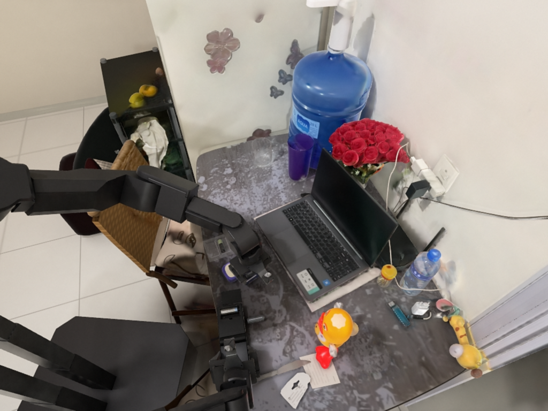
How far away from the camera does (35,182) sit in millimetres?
660

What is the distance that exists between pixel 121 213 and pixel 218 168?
408mm

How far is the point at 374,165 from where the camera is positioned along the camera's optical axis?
3.354ft

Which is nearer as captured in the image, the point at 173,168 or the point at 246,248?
the point at 246,248

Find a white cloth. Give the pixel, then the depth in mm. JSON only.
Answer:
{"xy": [155, 136], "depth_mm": 1725}

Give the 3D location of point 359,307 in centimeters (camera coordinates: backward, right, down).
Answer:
(-98.6, 25.9, 30.9)

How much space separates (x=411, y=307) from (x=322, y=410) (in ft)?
1.287

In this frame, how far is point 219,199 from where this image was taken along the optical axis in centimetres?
124.9

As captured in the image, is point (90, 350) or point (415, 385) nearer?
point (415, 385)

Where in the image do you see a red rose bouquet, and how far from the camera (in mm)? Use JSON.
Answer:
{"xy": [369, 137], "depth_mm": 973}

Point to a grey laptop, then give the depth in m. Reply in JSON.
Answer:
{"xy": [325, 265], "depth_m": 1.059}

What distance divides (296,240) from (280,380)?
0.431 m

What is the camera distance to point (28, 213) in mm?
683

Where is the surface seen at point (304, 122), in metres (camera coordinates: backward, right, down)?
(-1.191, 0.112, -0.302)

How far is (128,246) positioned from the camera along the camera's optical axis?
3.983 ft

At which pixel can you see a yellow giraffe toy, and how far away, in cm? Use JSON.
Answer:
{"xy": [464, 352], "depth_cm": 85.8}

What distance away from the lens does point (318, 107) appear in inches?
43.39

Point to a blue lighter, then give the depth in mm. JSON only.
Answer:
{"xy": [405, 322], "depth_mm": 947}

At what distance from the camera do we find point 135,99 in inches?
63.54

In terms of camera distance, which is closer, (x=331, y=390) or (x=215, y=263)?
(x=331, y=390)

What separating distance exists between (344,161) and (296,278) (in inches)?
15.41

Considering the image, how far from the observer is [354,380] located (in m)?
0.864

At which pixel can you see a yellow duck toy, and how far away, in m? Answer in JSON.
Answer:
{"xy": [330, 321], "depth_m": 0.773}
